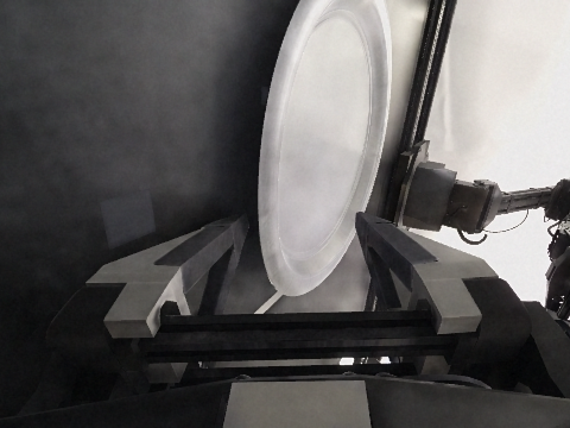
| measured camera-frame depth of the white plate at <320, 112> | 22.8 cm. |
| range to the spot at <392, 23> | 31.9 cm. |
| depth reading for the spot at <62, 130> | 9.7 cm. |
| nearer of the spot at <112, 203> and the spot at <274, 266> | The spot at <112, 203>. |
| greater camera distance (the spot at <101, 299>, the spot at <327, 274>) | The spot at <327, 274>. |
